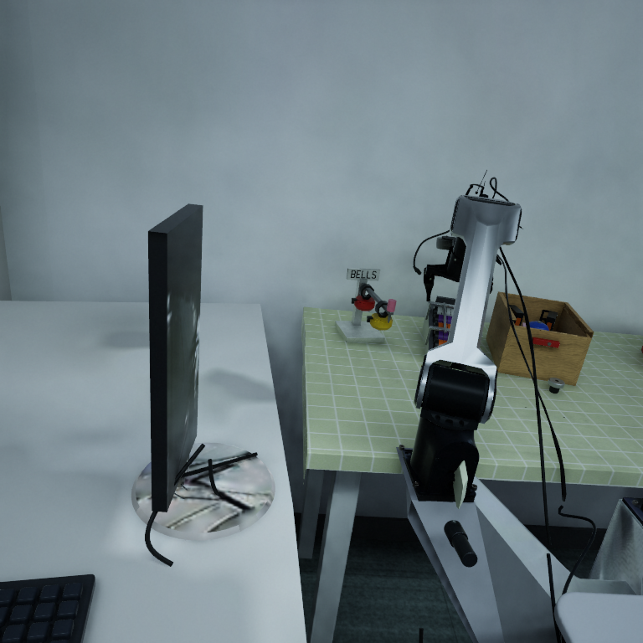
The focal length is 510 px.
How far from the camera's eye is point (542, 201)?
1229 mm

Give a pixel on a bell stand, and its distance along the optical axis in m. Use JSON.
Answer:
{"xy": [353, 333], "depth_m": 1.140}

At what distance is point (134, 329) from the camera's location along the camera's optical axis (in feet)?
3.501

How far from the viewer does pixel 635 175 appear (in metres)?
1.216

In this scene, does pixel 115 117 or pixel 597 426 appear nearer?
pixel 597 426

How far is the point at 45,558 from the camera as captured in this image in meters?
0.532

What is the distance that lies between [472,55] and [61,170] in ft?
3.083

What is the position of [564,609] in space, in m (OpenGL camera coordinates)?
(0.225, -0.266, -0.473)

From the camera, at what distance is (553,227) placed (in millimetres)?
1255

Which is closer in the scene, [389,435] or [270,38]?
[389,435]

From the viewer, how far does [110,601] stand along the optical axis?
496 millimetres

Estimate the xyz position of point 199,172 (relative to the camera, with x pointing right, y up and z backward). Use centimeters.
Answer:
(-27.8, 33.9, -116.3)

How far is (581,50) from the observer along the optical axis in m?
1.107

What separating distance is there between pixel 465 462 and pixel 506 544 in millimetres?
115

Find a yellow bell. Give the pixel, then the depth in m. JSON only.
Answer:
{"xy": [374, 321], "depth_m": 1.027}

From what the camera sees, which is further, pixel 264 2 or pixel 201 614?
pixel 264 2

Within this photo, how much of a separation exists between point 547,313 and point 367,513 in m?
0.817

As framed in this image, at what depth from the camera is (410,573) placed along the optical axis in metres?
1.494

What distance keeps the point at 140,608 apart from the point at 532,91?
1.201m
